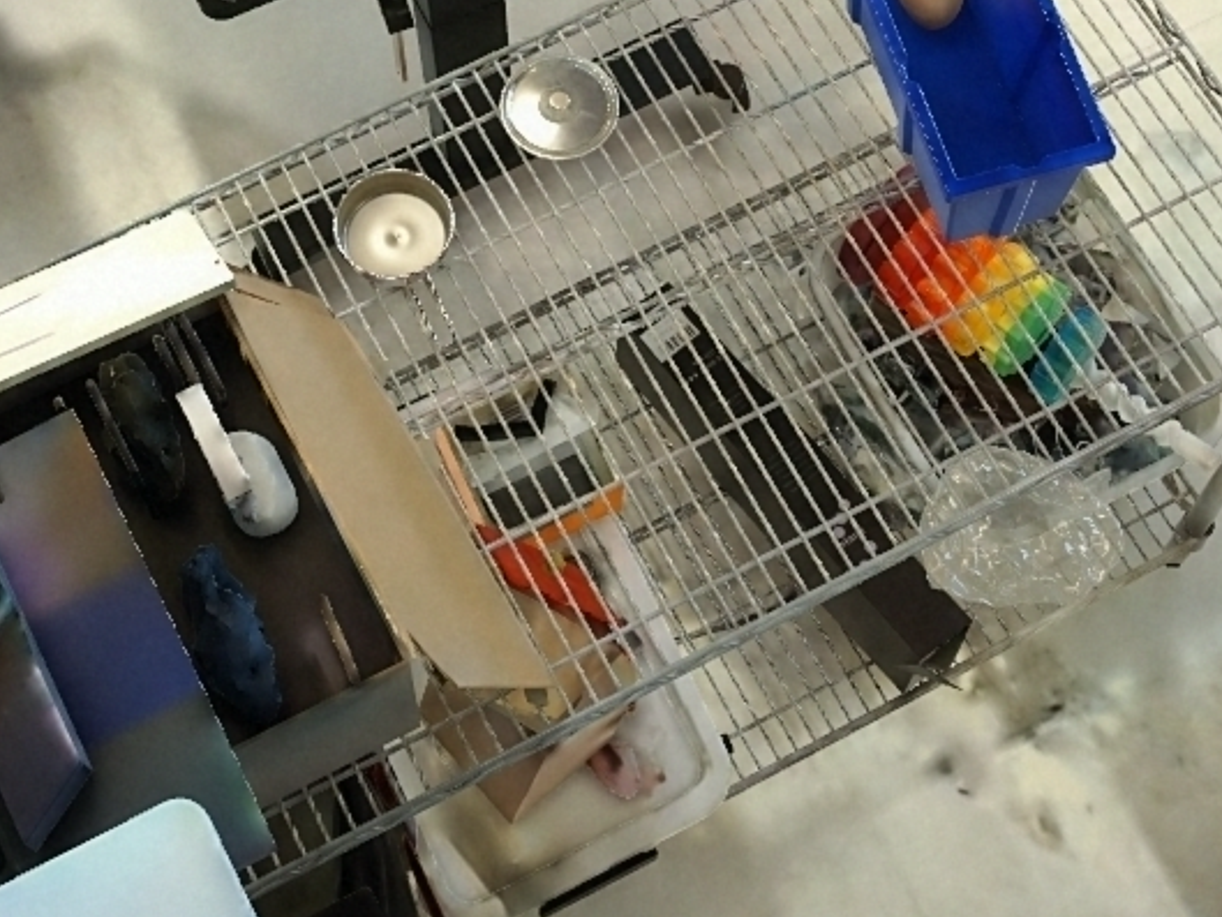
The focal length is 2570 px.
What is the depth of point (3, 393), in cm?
183.2
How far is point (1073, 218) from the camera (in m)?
2.594
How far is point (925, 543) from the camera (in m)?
1.978
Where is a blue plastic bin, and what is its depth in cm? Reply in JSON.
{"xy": [992, 132], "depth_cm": 210.9}
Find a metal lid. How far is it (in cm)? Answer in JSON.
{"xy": [539, 95], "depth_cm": 213.8}
